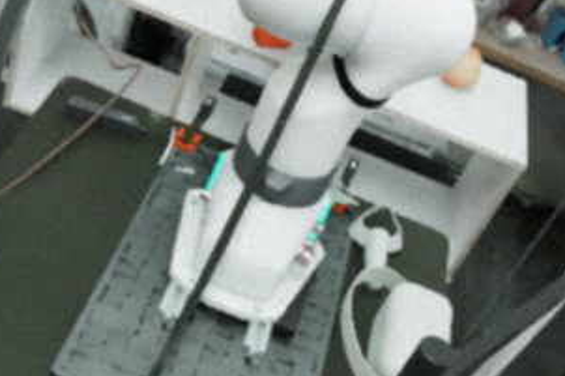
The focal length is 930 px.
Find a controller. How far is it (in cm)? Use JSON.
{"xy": [380, 245], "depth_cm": 124.9}
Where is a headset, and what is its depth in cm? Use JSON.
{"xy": [414, 303], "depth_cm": 108.9}
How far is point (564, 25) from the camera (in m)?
2.112
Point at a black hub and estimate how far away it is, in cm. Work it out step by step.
Location: (113, 120)
Edges: (99, 116), (138, 129)
Size in pixels = sqrt((138 - 99)^2 + (129 - 116)^2) = 41 px
Real size ≈ 5.4 cm
Distance from the camera = focal length * real size / size in pixels = 930 * 5.4 / 41 = 122.5 cm
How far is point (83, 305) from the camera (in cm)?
103.7
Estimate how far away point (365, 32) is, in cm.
91.4
